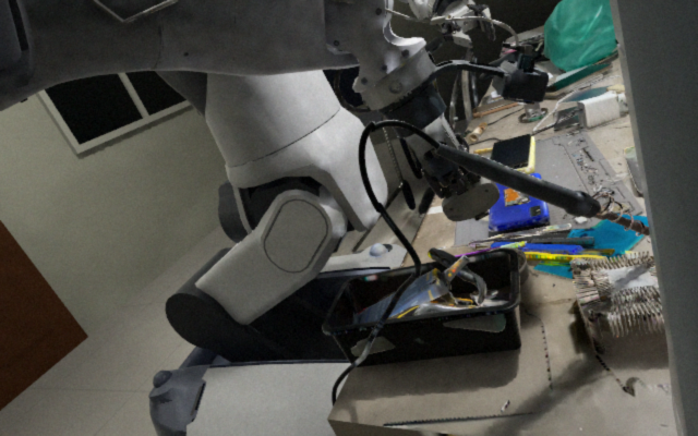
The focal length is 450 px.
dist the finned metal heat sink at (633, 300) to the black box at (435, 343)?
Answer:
16.9 centimetres
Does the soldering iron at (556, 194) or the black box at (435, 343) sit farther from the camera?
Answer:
The black box
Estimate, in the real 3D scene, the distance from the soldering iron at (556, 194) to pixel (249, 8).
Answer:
26.6 centimetres
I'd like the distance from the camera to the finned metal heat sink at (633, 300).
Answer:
35.5 centimetres
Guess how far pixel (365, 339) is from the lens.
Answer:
44.3 centimetres
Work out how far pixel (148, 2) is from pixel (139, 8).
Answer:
0.7 centimetres
